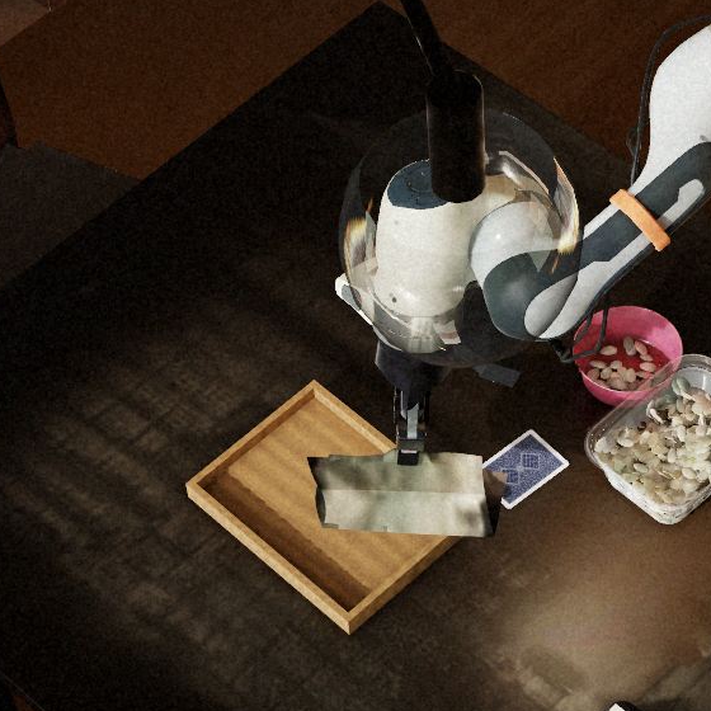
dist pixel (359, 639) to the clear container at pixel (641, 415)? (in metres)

0.39

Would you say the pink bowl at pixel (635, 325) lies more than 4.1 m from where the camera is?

no

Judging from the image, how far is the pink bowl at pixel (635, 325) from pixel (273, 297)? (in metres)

0.41

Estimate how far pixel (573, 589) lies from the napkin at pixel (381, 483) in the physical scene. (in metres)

0.24

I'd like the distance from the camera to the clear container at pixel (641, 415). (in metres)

2.73

